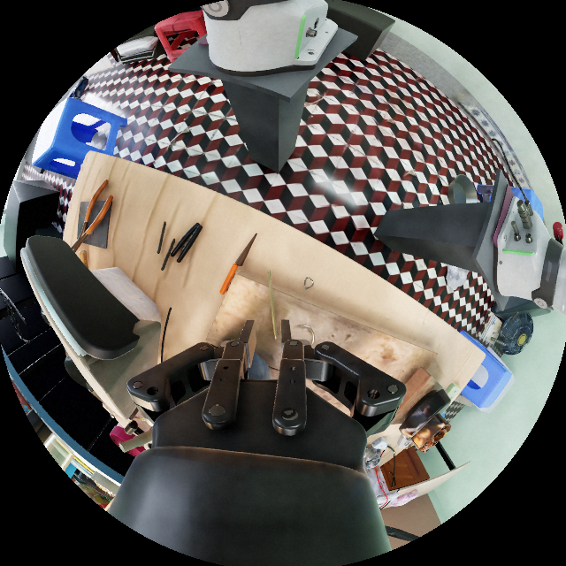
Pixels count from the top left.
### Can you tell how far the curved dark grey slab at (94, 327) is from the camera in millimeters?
92

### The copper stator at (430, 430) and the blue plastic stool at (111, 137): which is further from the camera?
blue plastic stool

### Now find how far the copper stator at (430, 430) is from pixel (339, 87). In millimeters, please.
1254

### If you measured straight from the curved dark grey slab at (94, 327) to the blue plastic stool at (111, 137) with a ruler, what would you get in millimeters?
1161

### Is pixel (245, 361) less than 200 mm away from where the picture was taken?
yes

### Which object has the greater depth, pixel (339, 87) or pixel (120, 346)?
pixel (339, 87)

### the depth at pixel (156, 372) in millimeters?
79

